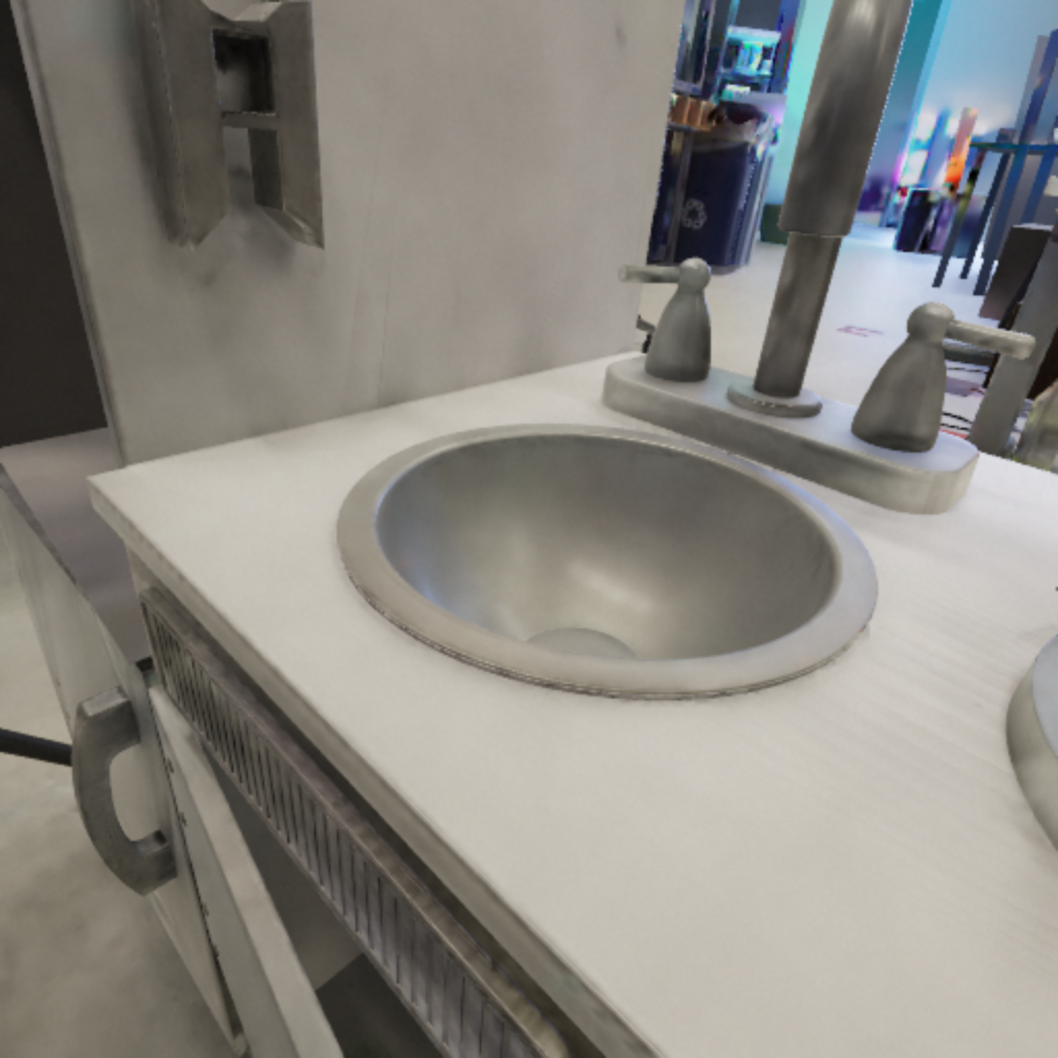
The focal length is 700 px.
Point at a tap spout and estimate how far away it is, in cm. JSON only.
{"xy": [848, 106], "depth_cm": 17.4}
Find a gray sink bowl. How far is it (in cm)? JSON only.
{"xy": [647, 616], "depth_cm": 27.6}
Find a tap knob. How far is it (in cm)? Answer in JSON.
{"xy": [916, 362], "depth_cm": 24.9}
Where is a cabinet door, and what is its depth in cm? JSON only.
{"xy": [213, 848], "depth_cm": 21.7}
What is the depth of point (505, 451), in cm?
28.1
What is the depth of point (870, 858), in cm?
12.3
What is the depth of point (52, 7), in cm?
17.9
